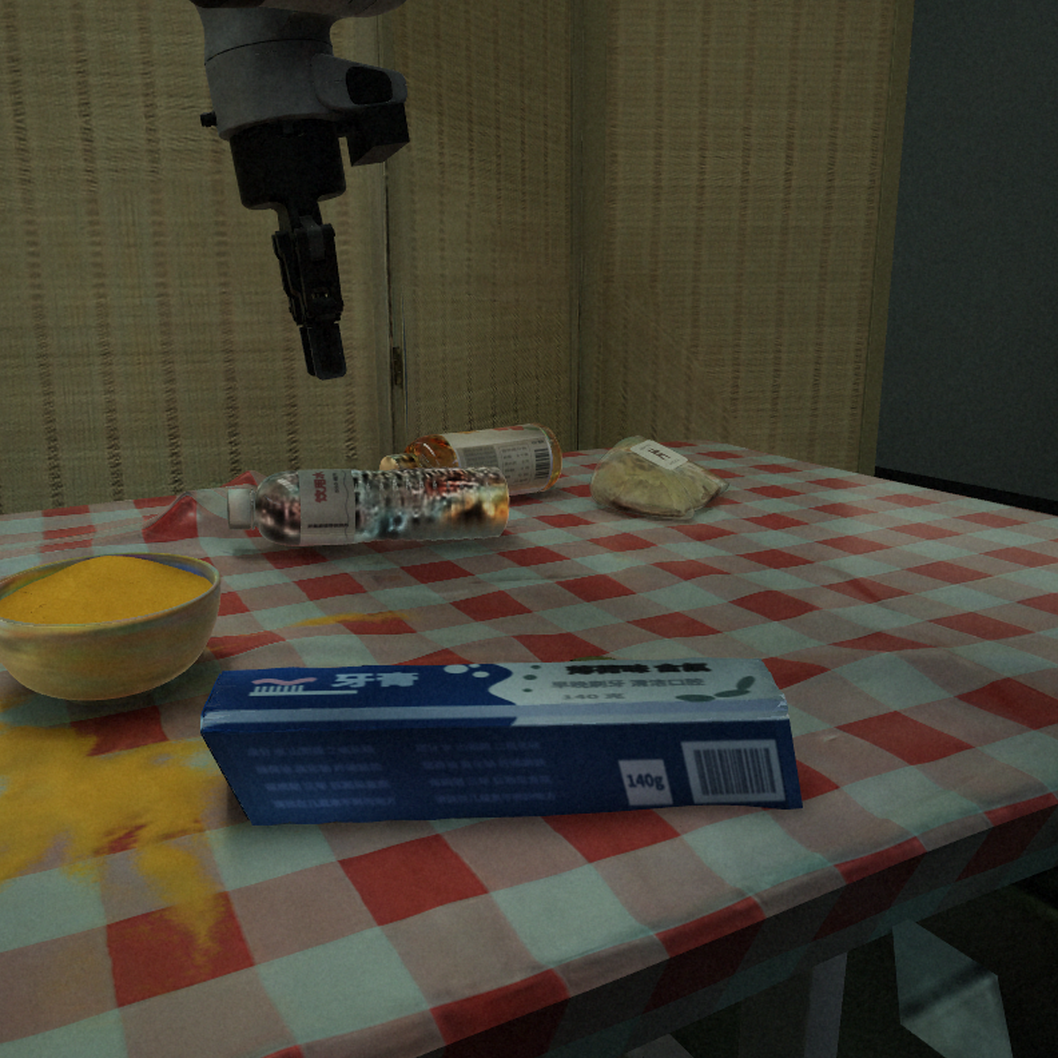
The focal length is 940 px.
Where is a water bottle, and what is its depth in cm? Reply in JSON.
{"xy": [303, 518], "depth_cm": 68.4}
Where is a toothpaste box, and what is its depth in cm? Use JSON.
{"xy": [528, 739], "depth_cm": 35.1}
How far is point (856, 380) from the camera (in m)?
1.50
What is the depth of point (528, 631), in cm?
54.6
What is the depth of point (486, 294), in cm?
119.0
